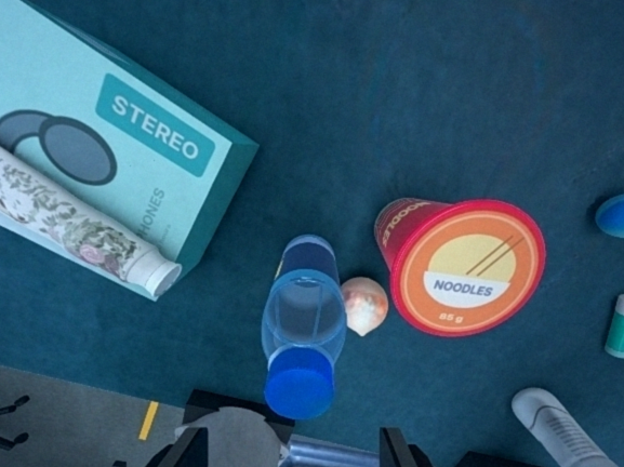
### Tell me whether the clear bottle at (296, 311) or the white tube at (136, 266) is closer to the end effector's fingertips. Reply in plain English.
The clear bottle is nearer.

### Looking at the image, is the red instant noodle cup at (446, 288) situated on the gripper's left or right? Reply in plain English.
That's right.

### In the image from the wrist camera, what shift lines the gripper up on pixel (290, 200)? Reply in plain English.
Translate 0.9in to the left and 5.3in up.

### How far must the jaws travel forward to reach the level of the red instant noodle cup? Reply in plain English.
3.3in ahead.

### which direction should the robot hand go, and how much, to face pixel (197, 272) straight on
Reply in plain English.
Move the gripper 5.8in to the left and 1.8in up.

